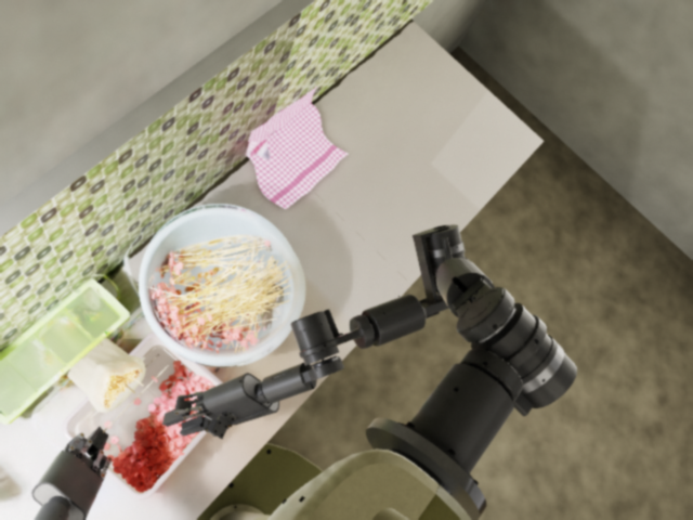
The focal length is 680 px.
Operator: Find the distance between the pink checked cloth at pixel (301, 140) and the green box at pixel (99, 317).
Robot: Approximately 0.66 m.
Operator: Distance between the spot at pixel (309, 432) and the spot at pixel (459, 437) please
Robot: About 1.52 m, straight-line.
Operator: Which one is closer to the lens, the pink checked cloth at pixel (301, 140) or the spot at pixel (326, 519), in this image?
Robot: Pretty sure it's the spot at pixel (326, 519).
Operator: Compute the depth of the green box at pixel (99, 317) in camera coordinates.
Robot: Close to 1.40 m.
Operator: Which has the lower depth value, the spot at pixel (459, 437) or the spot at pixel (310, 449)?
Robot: Going with the spot at pixel (459, 437).
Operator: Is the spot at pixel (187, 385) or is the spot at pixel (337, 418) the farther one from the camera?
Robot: The spot at pixel (337, 418) is more distant.
